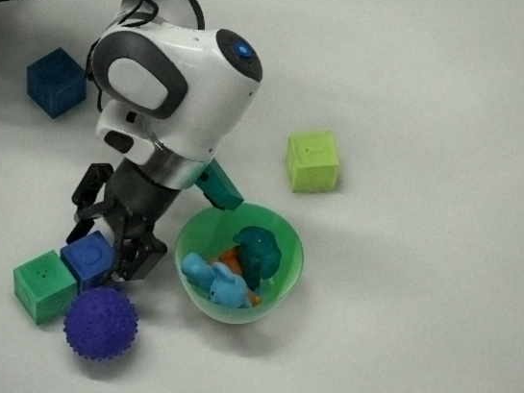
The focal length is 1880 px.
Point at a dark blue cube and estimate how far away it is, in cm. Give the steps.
Pixel: (45, 75)
Opposite edges: (41, 58), (72, 108)
Apparent span = sqrt((72 - 41)**2 + (108 - 58)**2) = 59 px
True span ~ 7.5 cm
Distance from the camera = focal length * true span / apparent span = 1880 * 7.5 / 59 = 239.0 cm
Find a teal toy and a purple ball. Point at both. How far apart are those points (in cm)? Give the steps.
Teal toy: at (265, 253), depth ~ 221.2 cm
Purple ball: at (92, 326), depth ~ 211.8 cm
Offset in the image plane ~ 20.7 cm
Depth offset = 221.2 - 211.8 = 9.4 cm
Total distance = sqrt(offset in the image plane**2 + depth offset**2) = sqrt(20.7**2 + 9.4**2) = 22.7 cm
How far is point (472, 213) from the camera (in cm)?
236.6
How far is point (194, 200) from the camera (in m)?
2.330
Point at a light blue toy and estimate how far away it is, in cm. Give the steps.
Pixel: (226, 282)
Opposite edges: (184, 258), (250, 308)
Apparent span = sqrt((250 - 184)**2 + (308 - 258)**2) = 83 px
True span ~ 9.7 cm
Distance from the camera = focal length * true span / apparent span = 1880 * 9.7 / 83 = 219.7 cm
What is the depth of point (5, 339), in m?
2.182
